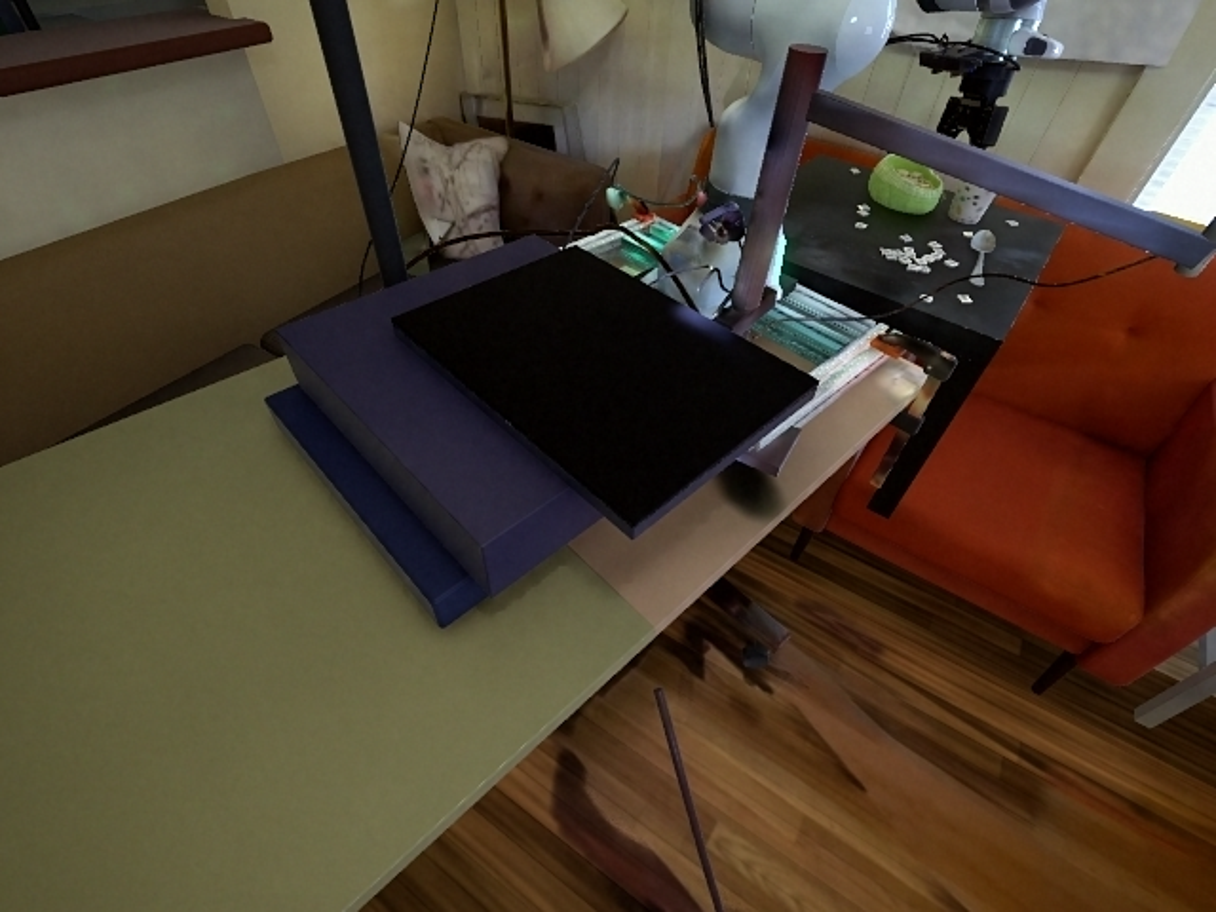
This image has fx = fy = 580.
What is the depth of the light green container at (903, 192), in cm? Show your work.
Physical span ≈ 15.1 cm
Opposite edges: (872, 173), (942, 200)
Span in pixels = √((942 − 872)² + (200 − 173)²) = 75 px
Distance from the camera = focal length × physical span / span in pixels = 580 × 15.1 / 75 = 116.8 cm
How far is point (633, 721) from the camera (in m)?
1.362
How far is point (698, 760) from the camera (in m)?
1.307
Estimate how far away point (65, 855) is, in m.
0.410
